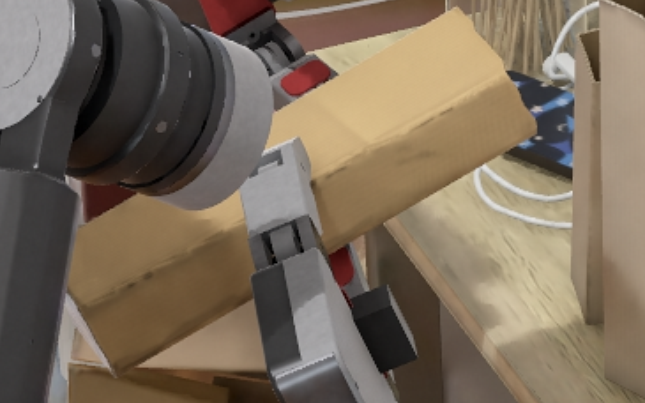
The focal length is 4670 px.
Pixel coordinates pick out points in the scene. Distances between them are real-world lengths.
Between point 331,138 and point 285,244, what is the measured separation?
0.156m

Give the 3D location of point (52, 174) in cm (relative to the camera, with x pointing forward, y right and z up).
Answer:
(236.1, -13.7, 1.4)

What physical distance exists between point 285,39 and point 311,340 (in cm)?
51.5

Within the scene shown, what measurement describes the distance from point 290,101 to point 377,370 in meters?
0.363

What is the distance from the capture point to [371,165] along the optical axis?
8.903ft

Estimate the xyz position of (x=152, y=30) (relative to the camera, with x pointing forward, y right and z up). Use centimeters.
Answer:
(241.1, -8.8, 8.8)

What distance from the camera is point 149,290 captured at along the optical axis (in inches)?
106.38

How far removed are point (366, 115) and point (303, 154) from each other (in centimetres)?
6.0

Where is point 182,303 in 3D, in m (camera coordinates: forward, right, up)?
(2.712, -0.081, -0.059)

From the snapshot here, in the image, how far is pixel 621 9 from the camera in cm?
283.1

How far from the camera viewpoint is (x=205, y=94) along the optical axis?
2.431m

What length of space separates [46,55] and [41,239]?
96mm

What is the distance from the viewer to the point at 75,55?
7.750ft

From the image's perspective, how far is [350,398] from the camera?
8.188 feet

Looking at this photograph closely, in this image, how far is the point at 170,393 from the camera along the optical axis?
3887 millimetres

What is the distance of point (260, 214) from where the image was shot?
8.610ft

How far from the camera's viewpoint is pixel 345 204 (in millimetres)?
2719
